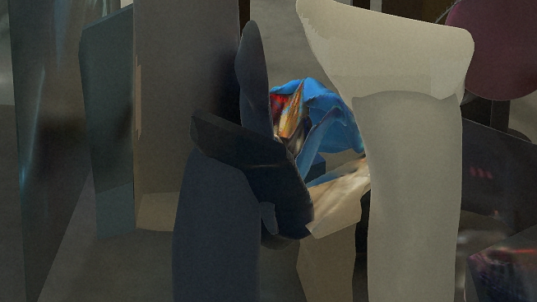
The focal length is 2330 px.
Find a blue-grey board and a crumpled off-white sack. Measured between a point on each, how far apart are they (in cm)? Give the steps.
Blue-grey board: at (112, 106), depth ≈ 464.3 cm
Crumpled off-white sack: at (427, 77), depth ≈ 448.0 cm
Offset across the image ≈ 62.3 cm
Depth offset = 464.3 − 448.0 = 16.3 cm
Straight-line distance = √(offset across the image² + depth offset²) = √(62.3² + 16.3²) = 64.4 cm
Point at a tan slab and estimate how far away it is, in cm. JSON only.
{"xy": [335, 253], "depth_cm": 454.2}
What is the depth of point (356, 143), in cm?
473.4
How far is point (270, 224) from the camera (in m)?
4.49
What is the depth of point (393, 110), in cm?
446.3
